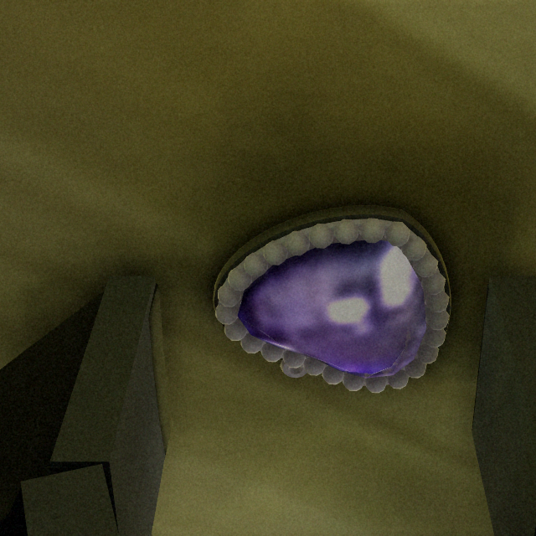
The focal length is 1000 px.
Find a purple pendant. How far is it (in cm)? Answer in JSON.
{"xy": [376, 275], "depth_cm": 13.2}
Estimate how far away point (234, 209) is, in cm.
13.3
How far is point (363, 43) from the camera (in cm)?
11.8
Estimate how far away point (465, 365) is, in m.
0.15
